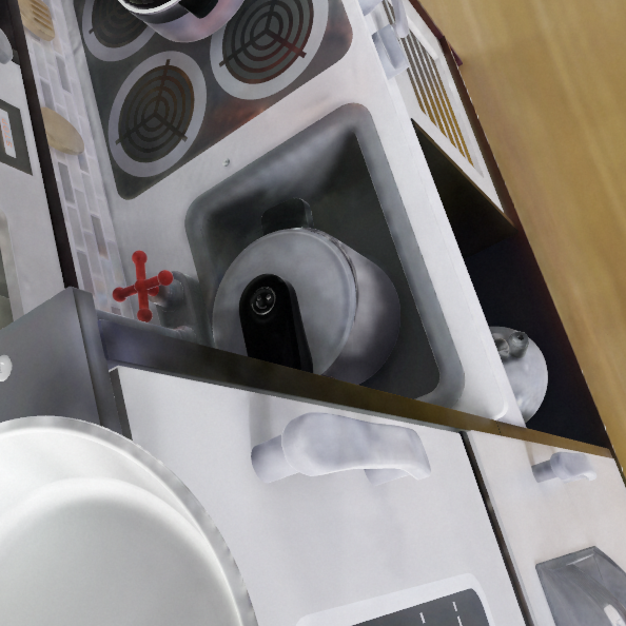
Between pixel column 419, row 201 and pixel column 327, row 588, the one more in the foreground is pixel column 327, row 588.
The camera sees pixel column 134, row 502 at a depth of 17 cm.
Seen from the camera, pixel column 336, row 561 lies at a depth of 26 cm.
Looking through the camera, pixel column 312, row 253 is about 58 cm away.
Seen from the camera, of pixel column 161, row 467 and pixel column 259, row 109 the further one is pixel column 259, row 109.
